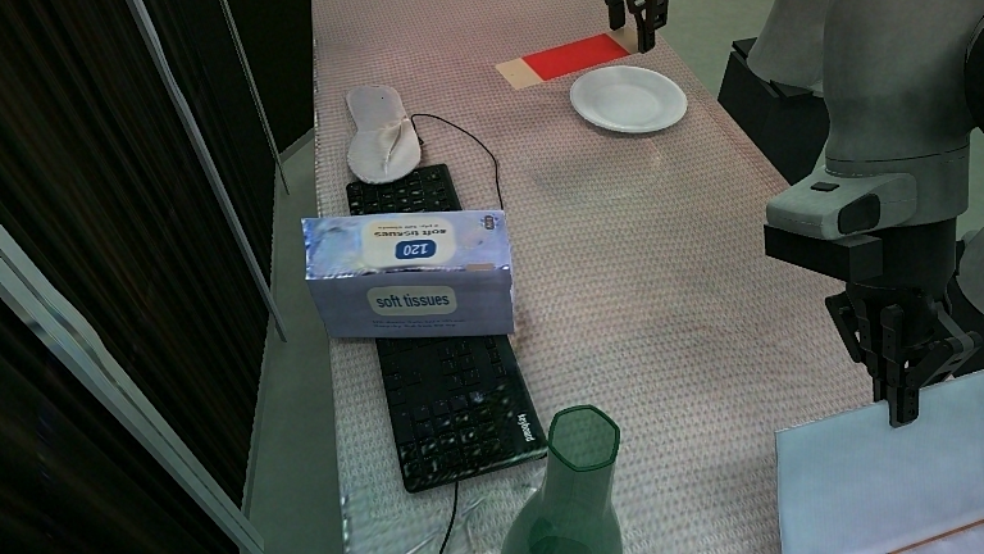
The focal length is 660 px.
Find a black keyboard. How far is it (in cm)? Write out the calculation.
Pixel: (492, 423)
Opposite edges: (389, 416), (527, 388)
Size in pixels = sqrt((527 - 389)^2 + (416 - 388)^2) = 141 px
Physical size: about 14.3 cm
Distance from the camera = focal length * physical size / size in pixels = 660 * 14.3 / 141 = 66.9 cm
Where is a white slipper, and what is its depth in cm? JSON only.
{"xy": [383, 158], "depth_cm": 91.1}
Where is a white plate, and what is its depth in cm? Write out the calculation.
Pixel: (651, 104)
Opposite edges: (570, 99), (686, 99)
Size in pixels = 686 - 570 = 116 px
Physical size: about 17.6 cm
Distance from the camera = focal length * physical size / size in pixels = 660 * 17.6 / 116 = 100.1 cm
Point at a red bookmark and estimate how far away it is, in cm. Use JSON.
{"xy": [572, 60], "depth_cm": 86.9}
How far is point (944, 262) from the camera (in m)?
0.46
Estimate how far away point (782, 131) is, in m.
1.09
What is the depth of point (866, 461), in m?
0.53
